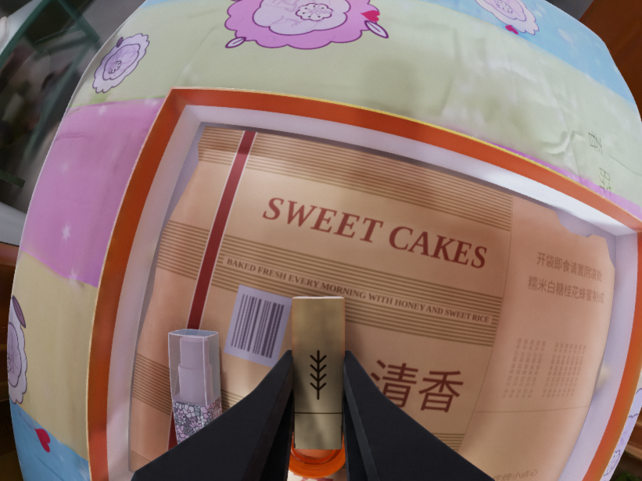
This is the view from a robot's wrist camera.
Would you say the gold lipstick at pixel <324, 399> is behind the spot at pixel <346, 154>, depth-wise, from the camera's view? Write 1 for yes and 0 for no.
0

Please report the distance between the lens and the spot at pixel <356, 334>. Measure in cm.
12.5 centimetres

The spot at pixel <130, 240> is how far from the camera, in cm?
11.5 centimetres

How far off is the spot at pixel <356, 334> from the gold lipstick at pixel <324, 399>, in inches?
1.6 inches

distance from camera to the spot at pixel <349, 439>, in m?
0.079 metres

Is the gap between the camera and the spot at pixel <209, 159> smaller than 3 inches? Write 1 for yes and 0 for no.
0

